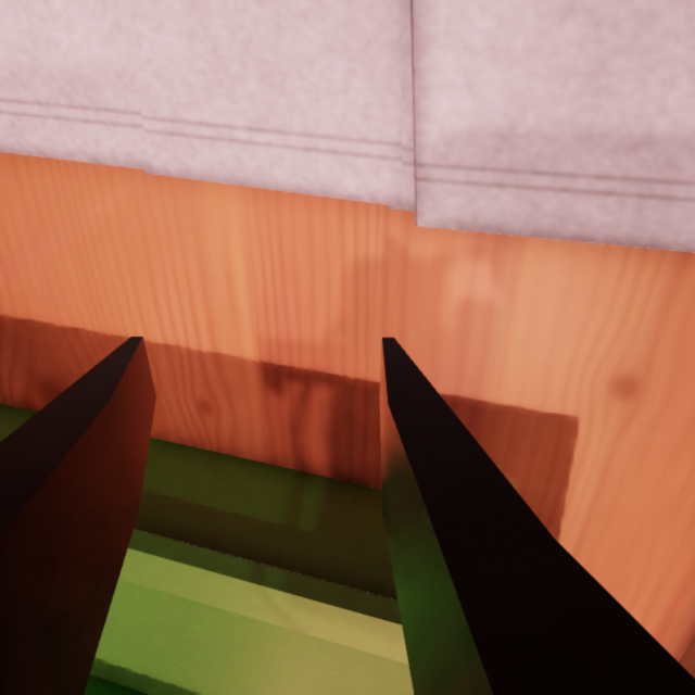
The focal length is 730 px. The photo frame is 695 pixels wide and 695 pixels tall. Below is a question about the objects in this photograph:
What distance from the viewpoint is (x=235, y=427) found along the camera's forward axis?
0.296 m

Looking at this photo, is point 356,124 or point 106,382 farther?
point 356,124

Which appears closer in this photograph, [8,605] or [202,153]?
[8,605]

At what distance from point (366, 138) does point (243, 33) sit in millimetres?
41

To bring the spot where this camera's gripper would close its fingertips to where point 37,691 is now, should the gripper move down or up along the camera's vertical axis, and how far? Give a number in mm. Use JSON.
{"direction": "down", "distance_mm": 28}

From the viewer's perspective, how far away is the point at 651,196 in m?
0.174

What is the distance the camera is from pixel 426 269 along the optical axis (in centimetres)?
21.9

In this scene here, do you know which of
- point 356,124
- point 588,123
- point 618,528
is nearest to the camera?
point 588,123

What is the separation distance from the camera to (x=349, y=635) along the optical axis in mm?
240

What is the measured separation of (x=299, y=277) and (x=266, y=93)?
0.061 metres

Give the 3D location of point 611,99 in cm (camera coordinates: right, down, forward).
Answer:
(5.9, -5.5, 16.4)

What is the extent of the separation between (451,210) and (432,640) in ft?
0.469

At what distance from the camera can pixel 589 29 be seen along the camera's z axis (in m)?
0.157

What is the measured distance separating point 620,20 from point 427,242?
0.078 meters

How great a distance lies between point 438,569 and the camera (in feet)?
0.202

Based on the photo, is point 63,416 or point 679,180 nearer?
point 63,416

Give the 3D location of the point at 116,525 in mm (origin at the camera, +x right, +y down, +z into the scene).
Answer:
(-27, 20, 84)

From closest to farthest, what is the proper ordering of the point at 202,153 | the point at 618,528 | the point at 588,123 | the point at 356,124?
the point at 588,123
the point at 356,124
the point at 202,153
the point at 618,528

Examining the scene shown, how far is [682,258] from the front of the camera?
0.190m

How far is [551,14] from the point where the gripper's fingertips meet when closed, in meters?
0.112

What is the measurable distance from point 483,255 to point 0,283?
7.65 inches

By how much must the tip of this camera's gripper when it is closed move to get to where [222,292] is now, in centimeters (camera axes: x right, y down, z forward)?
(-3.3, -2.4, 15.7)

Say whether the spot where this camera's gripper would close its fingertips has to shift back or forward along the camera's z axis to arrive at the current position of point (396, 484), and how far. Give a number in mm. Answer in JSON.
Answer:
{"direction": "back", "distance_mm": 18}

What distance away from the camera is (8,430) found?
328 mm

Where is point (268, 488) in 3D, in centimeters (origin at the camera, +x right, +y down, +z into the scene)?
(-3.1, 5.6, 29.1)

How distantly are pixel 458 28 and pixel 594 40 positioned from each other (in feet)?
0.097

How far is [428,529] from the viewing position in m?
0.064
